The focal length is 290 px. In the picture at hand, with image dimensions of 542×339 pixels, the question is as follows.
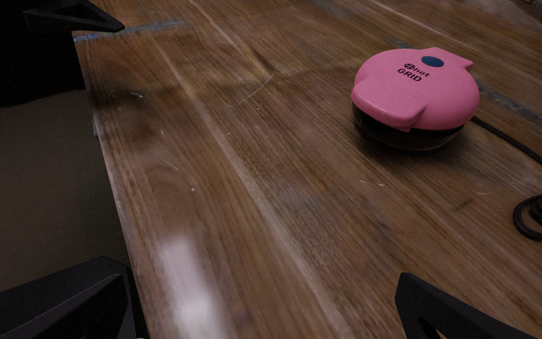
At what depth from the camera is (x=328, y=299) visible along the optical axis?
20.5cm

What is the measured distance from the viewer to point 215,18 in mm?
519

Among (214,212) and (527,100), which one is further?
(527,100)

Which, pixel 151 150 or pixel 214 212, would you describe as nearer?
pixel 214 212

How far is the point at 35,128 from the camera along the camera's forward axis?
5.168 feet

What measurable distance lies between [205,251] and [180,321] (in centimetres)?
5.1

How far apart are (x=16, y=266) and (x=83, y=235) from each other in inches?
9.14

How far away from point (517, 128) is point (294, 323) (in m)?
0.349

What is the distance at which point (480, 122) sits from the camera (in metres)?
0.340

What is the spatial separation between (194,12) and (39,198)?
4.052 feet

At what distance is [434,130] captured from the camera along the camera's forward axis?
266mm

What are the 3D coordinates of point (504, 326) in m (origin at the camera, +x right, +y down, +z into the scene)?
(0.056, 0.037, 0.068)

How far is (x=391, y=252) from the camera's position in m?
0.230

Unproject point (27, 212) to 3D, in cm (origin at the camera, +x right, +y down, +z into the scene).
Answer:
(-104.7, 18.6, 122.9)

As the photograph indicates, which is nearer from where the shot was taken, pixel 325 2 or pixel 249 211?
pixel 249 211

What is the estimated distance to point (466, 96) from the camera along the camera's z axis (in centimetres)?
26.0

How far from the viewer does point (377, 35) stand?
496 mm
